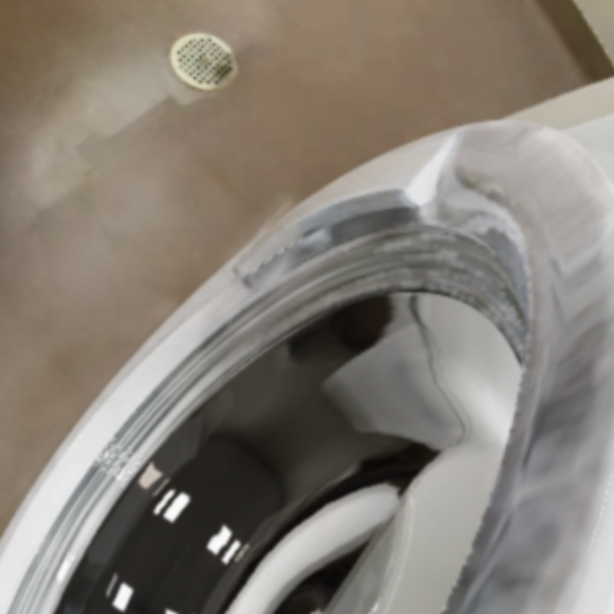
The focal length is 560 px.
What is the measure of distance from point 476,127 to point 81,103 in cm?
77.4

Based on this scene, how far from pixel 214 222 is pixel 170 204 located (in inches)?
3.17

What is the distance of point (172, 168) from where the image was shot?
35.95 inches

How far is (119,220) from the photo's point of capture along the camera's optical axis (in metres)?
0.853

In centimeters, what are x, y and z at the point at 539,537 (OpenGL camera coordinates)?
(3.3, -3.2, -7.0)

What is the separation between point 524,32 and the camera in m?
1.587

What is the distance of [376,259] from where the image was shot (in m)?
0.333

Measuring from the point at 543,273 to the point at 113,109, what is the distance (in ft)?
2.944

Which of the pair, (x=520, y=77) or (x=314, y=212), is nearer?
(x=314, y=212)

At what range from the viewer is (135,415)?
17.39 inches

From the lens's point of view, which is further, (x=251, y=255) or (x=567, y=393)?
(x=251, y=255)

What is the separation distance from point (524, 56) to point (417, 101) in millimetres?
589

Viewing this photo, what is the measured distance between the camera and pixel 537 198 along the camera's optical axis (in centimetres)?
16.1

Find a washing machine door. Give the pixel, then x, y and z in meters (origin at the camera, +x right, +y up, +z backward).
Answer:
(419, 549), at (0.059, -0.127, -0.271)

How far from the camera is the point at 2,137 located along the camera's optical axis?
2.530 feet

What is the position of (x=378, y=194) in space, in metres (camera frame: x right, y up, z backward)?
(0.034, 0.057, -0.279)

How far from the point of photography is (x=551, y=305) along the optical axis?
115 millimetres

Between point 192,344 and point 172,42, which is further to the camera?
point 172,42
